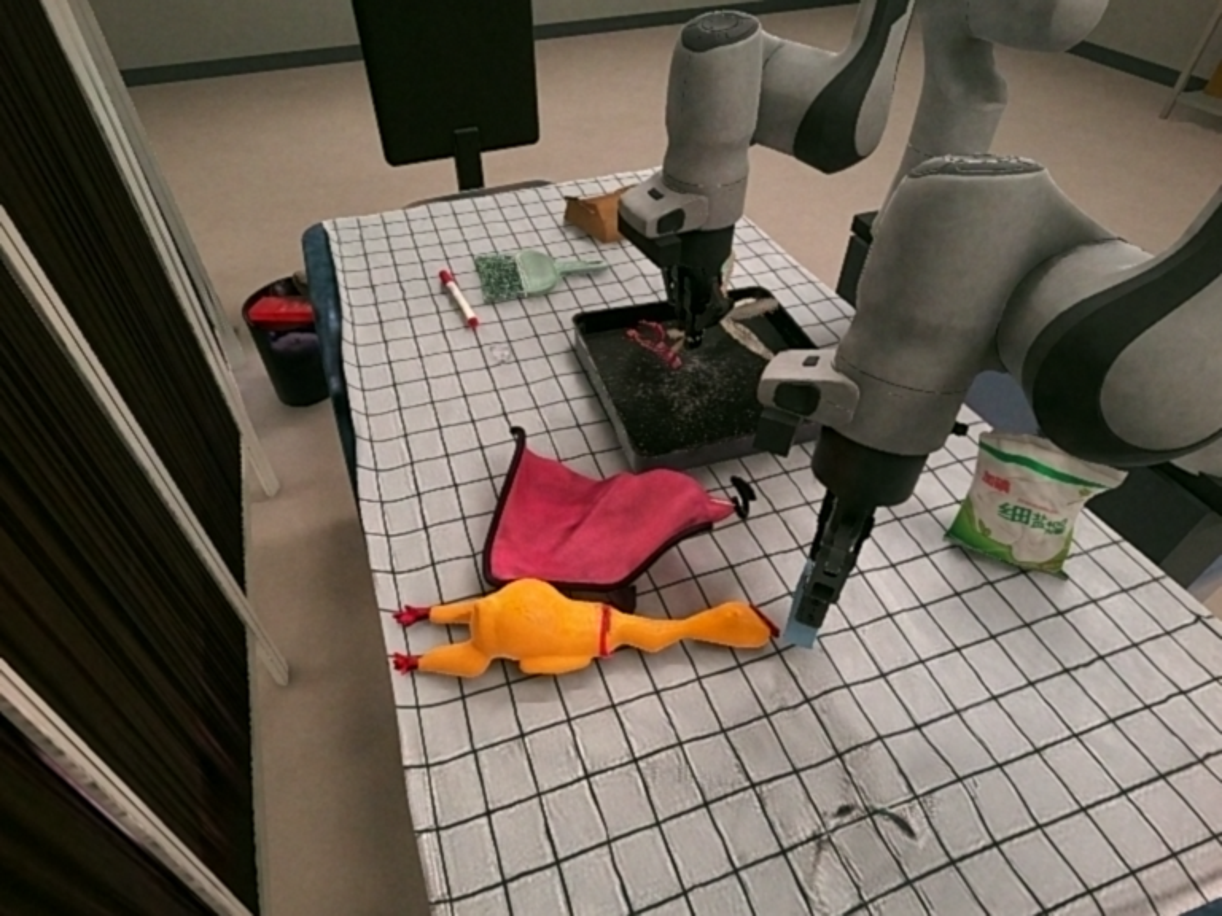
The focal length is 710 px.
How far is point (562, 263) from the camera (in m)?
1.057
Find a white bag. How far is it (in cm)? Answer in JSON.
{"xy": [1041, 504], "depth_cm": 61.7}
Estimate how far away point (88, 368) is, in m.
0.820
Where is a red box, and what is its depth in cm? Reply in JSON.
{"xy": [280, 306], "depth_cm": 169.8}
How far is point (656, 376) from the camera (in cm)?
88.5
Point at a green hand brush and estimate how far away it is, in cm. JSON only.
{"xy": [540, 280], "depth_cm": 102.3}
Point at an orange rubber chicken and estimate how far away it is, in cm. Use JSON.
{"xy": [572, 641], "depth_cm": 58.2}
